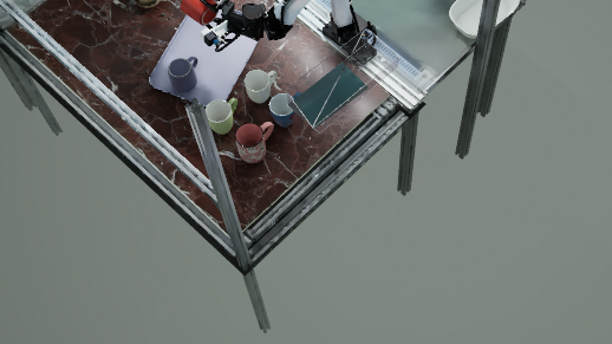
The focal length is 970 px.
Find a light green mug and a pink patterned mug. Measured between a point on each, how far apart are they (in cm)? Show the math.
Light green mug: at (216, 116), depth ≈ 311.2 cm
Pink patterned mug: at (254, 136), depth ≈ 307.3 cm
Offset across the image ≈ 14.3 cm
Depth offset = 311.2 − 307.3 = 3.9 cm
Distance = √(offset across the image² + depth offset²) = √(14.3² + 3.9²) = 14.8 cm
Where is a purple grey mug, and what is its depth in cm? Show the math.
Location: (180, 83)
Edges: (183, 57), (183, 93)
Size in the image = 93 − 57 = 36 px
Real size ≈ 11.5 cm
Depth = focal length × real size ÷ size in the image = 970 × 11.5 ÷ 36 = 309.9 cm
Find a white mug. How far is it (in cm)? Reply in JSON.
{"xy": [256, 88], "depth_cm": 317.2}
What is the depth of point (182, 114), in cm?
313.5
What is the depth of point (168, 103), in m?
3.150
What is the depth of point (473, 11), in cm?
336.4
